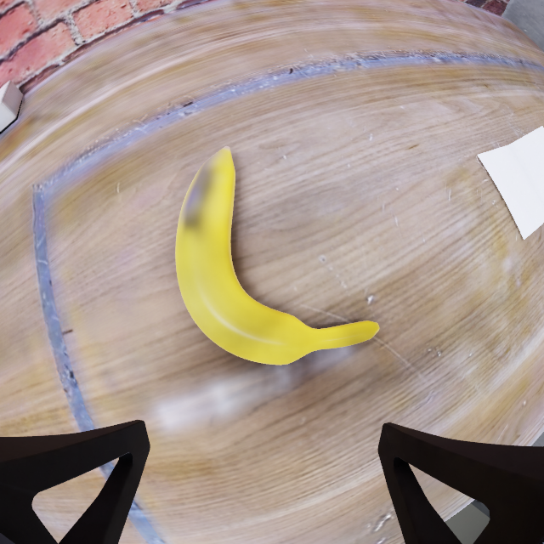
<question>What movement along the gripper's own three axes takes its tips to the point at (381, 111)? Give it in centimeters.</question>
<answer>Right: 11.1 centimeters, up: 21.2 centimeters and forward: 14.8 centimeters.</answer>
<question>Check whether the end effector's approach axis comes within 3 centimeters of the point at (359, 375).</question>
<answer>No.</answer>
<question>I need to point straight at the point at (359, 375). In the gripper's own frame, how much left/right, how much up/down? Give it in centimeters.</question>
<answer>Right: 6.4 centimeters and down: 1.4 centimeters.</answer>
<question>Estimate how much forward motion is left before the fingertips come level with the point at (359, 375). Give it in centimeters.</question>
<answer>~8.8 centimeters.</answer>
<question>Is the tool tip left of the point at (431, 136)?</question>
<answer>Yes.</answer>
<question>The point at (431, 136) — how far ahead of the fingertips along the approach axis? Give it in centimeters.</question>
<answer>~14.3 centimeters.</answer>
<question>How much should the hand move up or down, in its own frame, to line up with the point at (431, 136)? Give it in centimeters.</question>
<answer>Up: 19.0 centimeters.</answer>
